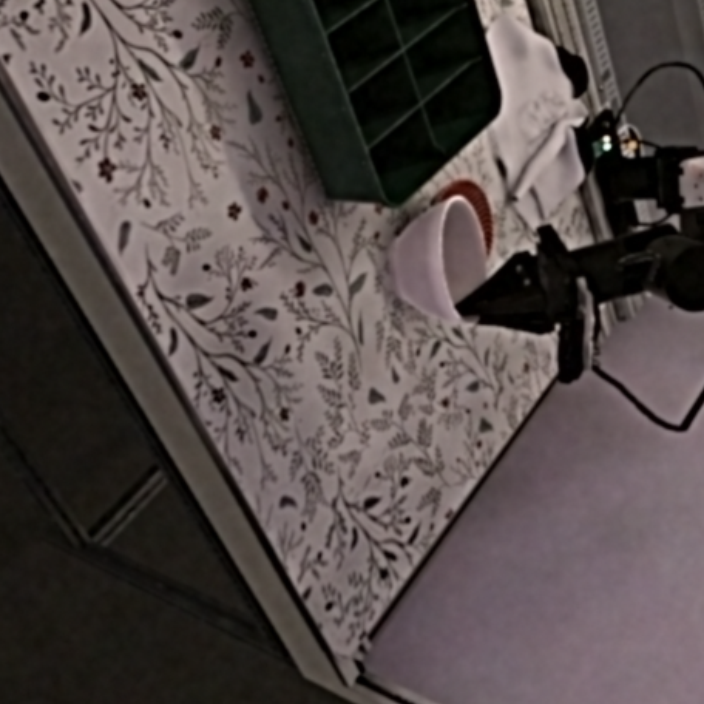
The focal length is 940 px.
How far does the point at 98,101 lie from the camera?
2.487 ft

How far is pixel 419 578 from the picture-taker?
1224 millimetres

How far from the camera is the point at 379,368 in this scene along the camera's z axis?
1.06m

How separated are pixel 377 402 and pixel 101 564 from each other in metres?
0.63

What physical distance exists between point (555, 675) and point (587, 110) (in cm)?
74.4

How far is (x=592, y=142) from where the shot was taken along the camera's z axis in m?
1.30

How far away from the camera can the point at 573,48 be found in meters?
1.32

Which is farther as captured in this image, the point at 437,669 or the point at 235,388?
the point at 437,669

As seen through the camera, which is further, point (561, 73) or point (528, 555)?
point (561, 73)

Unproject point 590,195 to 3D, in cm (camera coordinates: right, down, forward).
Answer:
(34.3, -23.0, 142.4)

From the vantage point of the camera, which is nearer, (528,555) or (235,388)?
(235,388)

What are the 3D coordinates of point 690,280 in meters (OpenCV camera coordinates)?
(0.277, -0.060, 0.818)

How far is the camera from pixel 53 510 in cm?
144.1

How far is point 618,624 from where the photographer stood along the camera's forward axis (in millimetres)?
1078

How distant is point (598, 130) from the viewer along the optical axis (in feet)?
4.51

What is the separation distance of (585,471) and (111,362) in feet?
2.20

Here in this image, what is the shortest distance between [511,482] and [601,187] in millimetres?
448

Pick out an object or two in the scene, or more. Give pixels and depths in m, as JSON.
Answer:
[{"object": "dark green box", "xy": [414, 50], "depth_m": 1.060}, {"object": "white cloth", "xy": [545, 104], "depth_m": 1.273}, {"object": "white bowl", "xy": [448, 236], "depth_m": 0.920}]
